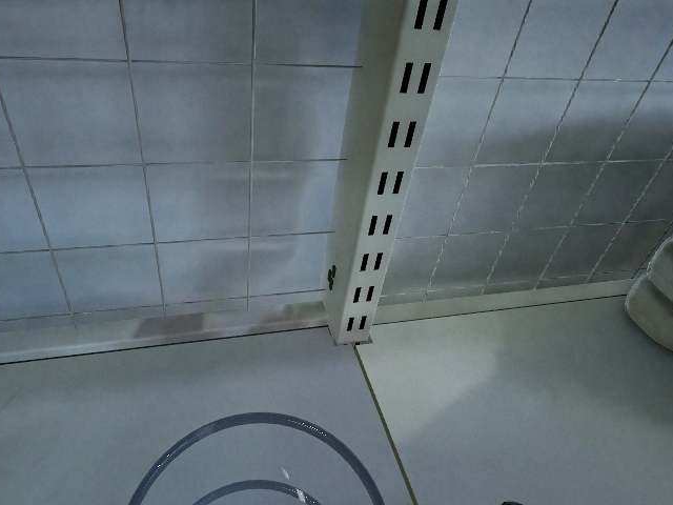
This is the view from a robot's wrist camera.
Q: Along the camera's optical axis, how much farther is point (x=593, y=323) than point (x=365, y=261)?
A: 113 millimeters.
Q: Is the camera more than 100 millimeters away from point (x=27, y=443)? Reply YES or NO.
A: YES.
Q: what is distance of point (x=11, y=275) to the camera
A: 344 millimeters.
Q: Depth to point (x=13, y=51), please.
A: 254 millimeters.
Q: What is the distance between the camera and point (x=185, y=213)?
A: 354 millimeters.
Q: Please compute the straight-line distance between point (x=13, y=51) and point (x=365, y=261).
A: 254 millimeters.
